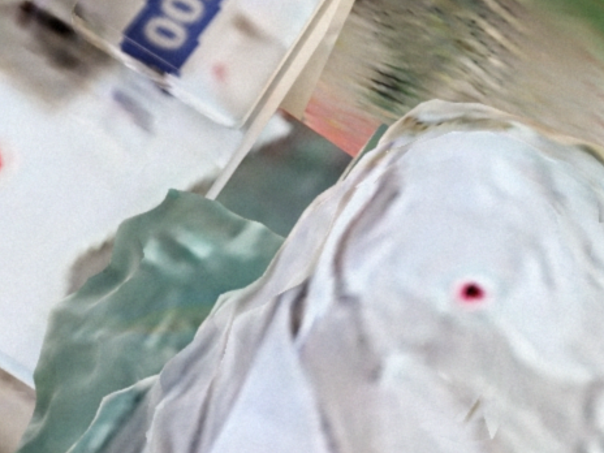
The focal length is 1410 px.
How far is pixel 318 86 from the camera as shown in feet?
2.057

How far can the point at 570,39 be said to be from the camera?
43.9cm

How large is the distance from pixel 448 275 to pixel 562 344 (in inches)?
1.35

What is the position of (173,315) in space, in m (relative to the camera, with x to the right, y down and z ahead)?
(-0.048, 0.033, 0.526)

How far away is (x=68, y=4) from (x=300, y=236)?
0.746 ft

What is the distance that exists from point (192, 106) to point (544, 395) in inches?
11.91

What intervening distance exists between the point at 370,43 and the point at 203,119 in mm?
117

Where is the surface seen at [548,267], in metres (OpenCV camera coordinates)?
(0.065, 0.011, 0.376)

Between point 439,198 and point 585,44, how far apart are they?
8.8cm

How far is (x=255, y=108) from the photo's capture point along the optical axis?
637 millimetres

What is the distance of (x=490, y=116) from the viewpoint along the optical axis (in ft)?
1.427

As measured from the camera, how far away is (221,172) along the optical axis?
639 millimetres

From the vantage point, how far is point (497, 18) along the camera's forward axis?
1.495 feet

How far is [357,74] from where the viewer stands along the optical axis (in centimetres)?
58.2

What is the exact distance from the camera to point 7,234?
613mm

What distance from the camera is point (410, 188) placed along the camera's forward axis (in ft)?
1.267

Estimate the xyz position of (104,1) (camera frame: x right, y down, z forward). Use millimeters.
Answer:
(-86, -98, 610)
